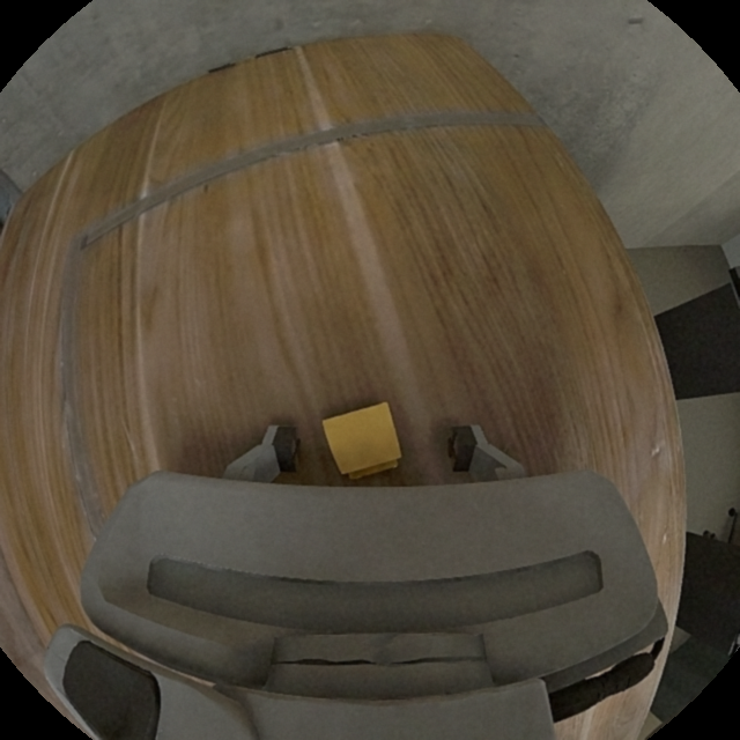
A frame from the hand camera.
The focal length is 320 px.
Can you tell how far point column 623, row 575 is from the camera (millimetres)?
approx. 63 mm
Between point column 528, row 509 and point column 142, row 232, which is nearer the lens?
point column 528, row 509
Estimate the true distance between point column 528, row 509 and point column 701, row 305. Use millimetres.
approx. 450 mm
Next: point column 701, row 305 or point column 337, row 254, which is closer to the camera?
point column 337, row 254
